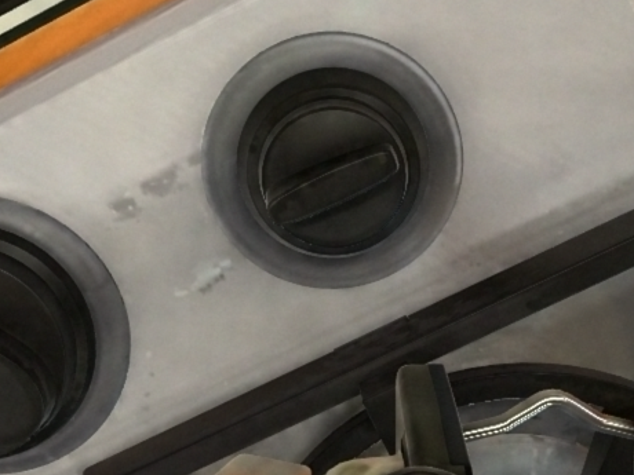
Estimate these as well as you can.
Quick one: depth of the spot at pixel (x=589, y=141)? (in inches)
8.0
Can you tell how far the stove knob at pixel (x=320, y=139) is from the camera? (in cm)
18.8
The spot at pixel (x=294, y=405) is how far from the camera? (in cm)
20.9
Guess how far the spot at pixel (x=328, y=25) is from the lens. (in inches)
7.8
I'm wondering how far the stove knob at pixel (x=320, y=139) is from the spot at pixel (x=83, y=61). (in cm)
5.3
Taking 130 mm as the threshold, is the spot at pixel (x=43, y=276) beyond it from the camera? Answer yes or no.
Yes.
